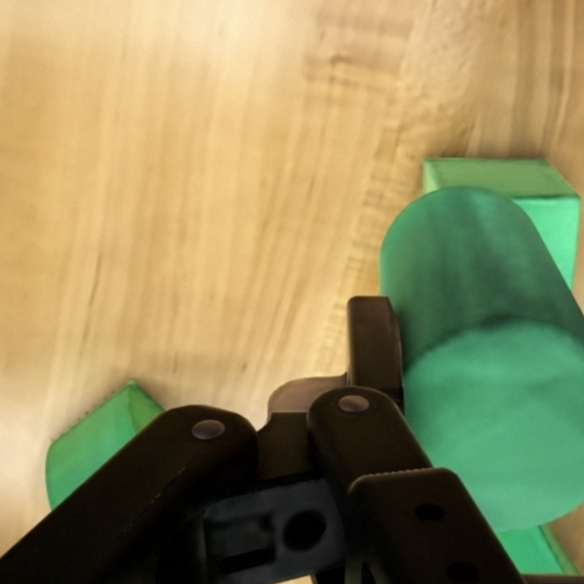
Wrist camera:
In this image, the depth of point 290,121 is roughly 0.26 meters.
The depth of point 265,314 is 0.29 meters.
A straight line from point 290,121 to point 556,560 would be 0.16 meters long.
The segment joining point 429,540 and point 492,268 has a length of 0.08 meters.
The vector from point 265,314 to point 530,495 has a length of 0.15 meters.
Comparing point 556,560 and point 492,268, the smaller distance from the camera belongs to point 492,268.
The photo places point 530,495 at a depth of 0.15 meters.
